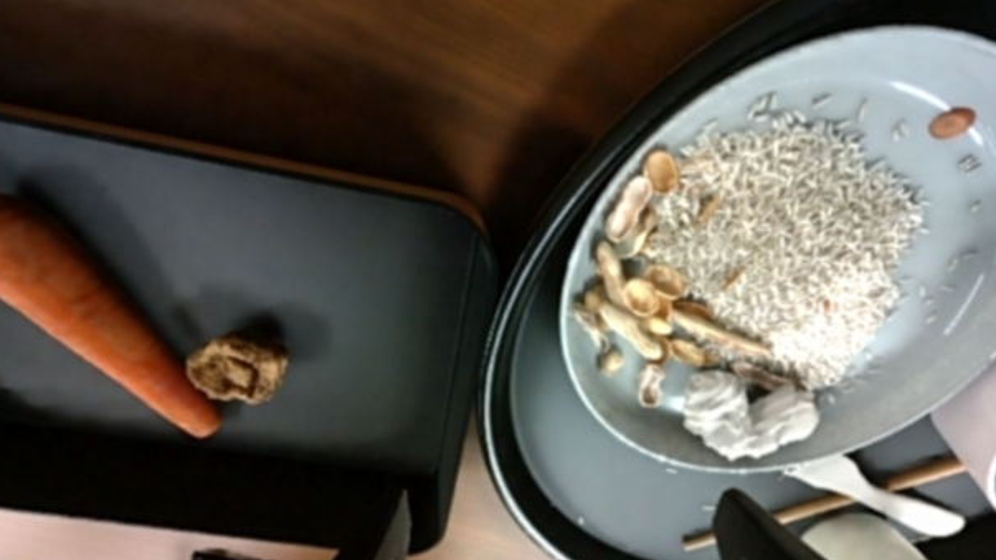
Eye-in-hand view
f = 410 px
Which one's nearer to the gripper jaws — the white crumpled tissue at pixel (722, 420) or the long orange scrap at pixel (23, 242)?
[1] the long orange scrap
[2] the white crumpled tissue
2
Which way and how far, horizontally and vertically, to line the fingers up with the grey plate at pixel (881, 90)?
[1] left by 5 inches; down by 4 inches
[2] right by 5 inches; down by 4 inches
[3] left by 5 inches; up by 4 inches
[4] right by 5 inches; up by 4 inches
4
Along the approach direction, how far must the gripper still advance to reach the spot at pixel (38, 547)?
[1] 6 inches
[2] 4 inches
2
quick check: the spot at pixel (645, 445) left or right of the tool tip
[1] left
[2] right
2
Is the spot at pixel (38, 547) left or right of the gripper, and by how much?
[1] right by 13 inches
[2] left by 13 inches
2
How far in front of the tool tip does the grey plate at pixel (881, 90) sit along the gripper's pointing direction, ignoring sideways offset?
[1] 2 inches
[2] 4 inches
[3] 1 inch
2
How deep is the spot at pixel (645, 445) relative to the fingertips, in the gripper's pointing direction?
[1] 6 inches
[2] 2 inches
[3] 1 inch
[4] 3 inches
4
